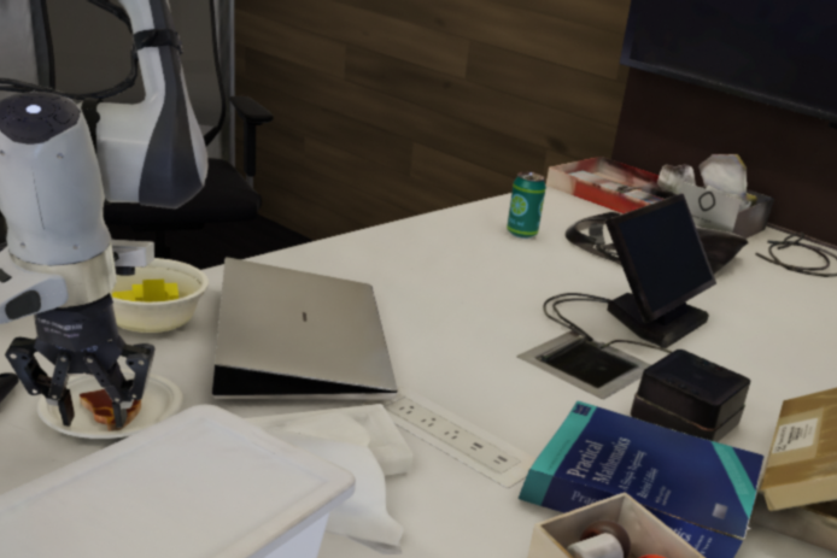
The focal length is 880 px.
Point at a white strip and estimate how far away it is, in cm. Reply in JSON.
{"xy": [446, 427], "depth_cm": 111.1}
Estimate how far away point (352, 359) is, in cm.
116.3
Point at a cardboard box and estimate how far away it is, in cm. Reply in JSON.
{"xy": [814, 505], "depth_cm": 108.4}
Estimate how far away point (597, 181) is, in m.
2.171
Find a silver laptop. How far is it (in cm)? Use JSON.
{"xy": [281, 329], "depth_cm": 117.7}
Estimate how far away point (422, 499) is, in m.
0.974
